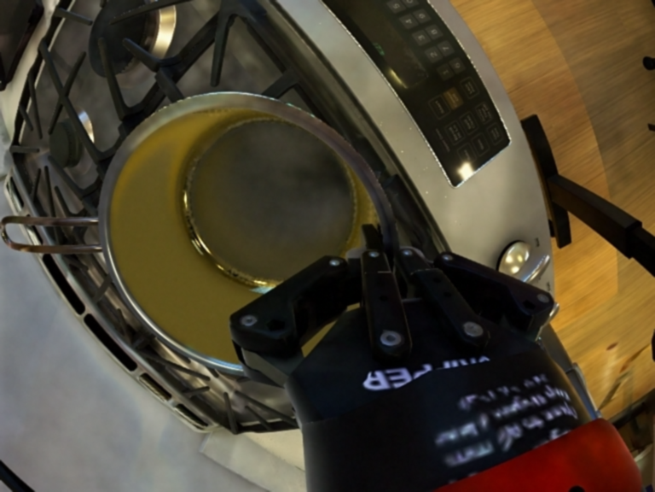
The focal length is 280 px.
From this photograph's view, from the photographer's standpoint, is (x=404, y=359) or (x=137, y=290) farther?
(x=137, y=290)

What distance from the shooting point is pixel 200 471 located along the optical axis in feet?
1.438

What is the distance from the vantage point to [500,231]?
24.5 cm

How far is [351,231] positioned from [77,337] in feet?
1.839

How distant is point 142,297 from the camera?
0.160 metres

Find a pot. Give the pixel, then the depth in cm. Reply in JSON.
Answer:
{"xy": [166, 230], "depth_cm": 20.1}

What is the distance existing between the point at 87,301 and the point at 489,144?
0.641 meters

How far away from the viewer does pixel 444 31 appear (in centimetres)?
19.1

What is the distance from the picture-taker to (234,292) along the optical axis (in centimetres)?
24.0

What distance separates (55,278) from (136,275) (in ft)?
1.425

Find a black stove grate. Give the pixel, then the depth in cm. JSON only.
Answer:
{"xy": [18, 160], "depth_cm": 29.6}

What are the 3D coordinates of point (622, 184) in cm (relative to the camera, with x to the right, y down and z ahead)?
(151.8, -31.9, 87.0)

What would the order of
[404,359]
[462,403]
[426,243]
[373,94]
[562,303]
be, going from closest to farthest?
1. [462,403]
2. [404,359]
3. [373,94]
4. [426,243]
5. [562,303]

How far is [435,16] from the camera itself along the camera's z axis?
186 mm

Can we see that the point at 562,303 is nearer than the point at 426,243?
No

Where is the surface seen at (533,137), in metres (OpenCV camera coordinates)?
(0.777, -0.410, 0.820)

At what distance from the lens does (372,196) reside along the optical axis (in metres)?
0.120

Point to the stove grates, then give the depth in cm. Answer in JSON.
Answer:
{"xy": [234, 425], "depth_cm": 45.8}

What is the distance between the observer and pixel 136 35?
21.2cm

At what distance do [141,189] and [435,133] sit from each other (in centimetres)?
22.6
